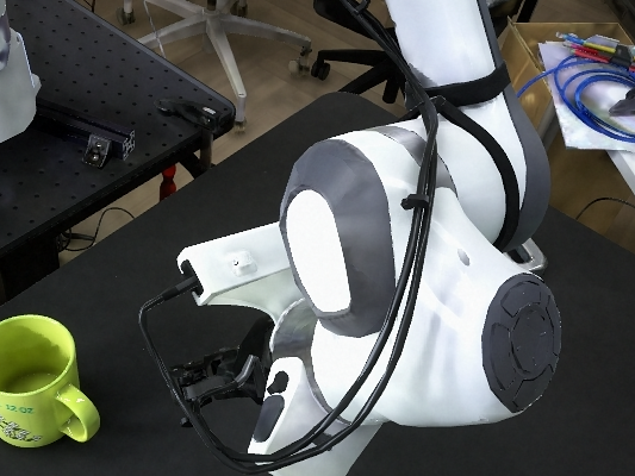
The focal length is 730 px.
Distance of the light grey chair at <197, 20> relative to the white sheet at <570, 125>? Answer in inches. Digits only. 54.1
Distance of the black chair at <398, 79> relative to the lime-green mug at <39, 411>? Answer in inches. Digits only. 70.0
Distance of the point at <134, 255> relative to the point at <607, 92>? Answer in inches. Digits only. 35.7
Distance of the point at <584, 293> relative to the point at <134, 377>? Answer in inches. Digits only. 22.2
